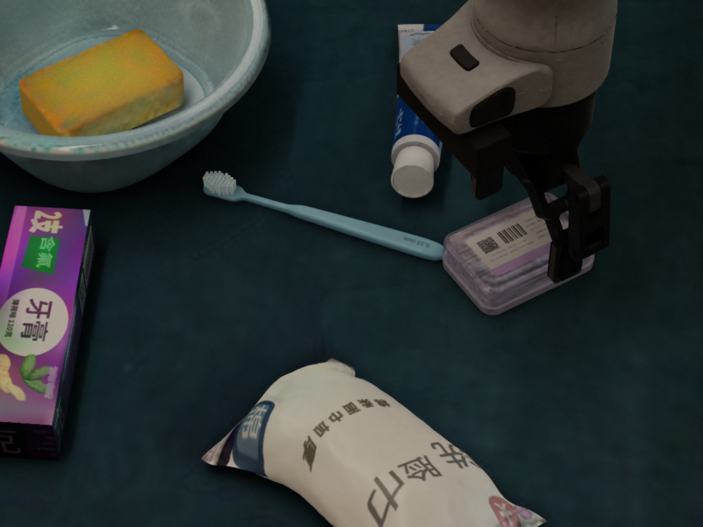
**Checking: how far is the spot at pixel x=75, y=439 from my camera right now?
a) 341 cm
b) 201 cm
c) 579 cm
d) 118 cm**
d)

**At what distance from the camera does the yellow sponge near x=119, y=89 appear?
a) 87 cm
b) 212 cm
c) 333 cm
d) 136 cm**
d)

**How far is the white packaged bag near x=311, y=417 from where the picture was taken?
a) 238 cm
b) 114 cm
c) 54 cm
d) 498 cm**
b)

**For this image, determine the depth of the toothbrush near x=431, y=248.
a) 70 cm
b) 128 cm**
b)

